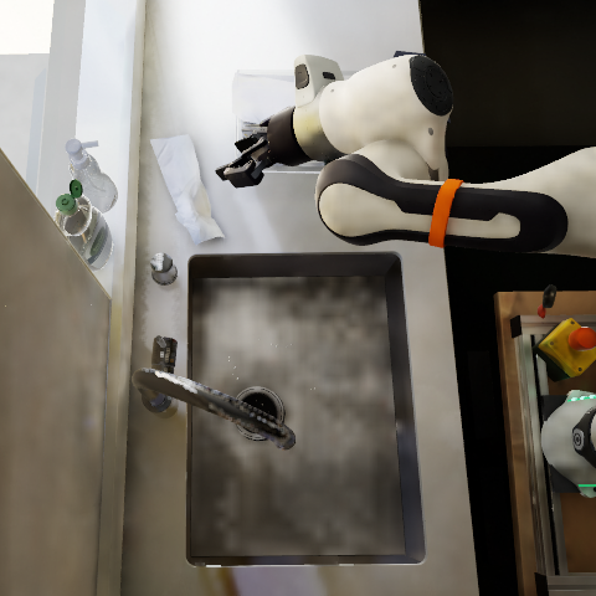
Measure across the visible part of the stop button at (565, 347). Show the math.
Physical size ≈ 9.1 cm
Endpoints: (550, 330), (585, 369)
Size in pixels = √((585 − 550)² + (369 − 330)²) = 52 px
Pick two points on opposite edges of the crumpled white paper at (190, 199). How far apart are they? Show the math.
Physical size ≈ 22.2 cm
Endpoints: (169, 137), (205, 240)
Size in pixels = √((205 − 169)² + (240 − 137)²) = 109 px
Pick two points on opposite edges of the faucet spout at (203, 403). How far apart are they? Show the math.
Physical size ≈ 22.5 cm
Endpoints: (131, 379), (295, 435)
Size in pixels = √((295 − 131)² + (435 − 379)²) = 173 px
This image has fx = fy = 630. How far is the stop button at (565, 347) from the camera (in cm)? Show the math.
Depth = focal length × physical size / size in pixels = 630 × 9.1 / 52 = 110.2 cm
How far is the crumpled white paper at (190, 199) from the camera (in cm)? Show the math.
Depth = focal length × physical size / size in pixels = 630 × 22.2 / 109 = 128.3 cm
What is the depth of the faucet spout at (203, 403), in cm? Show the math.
Depth = focal length × physical size / size in pixels = 630 × 22.5 / 173 = 81.9 cm
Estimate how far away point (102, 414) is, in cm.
101.1
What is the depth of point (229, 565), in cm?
107.3
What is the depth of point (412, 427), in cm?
115.4
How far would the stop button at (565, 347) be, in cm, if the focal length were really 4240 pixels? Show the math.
Depth = focal length × physical size / size in pixels = 4240 × 9.1 / 52 = 742.0 cm
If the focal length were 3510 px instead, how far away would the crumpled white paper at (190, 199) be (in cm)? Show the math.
Depth = focal length × physical size / size in pixels = 3510 × 22.2 / 109 = 714.9 cm
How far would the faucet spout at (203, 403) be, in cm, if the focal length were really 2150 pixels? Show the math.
Depth = focal length × physical size / size in pixels = 2150 × 22.5 / 173 = 279.6 cm
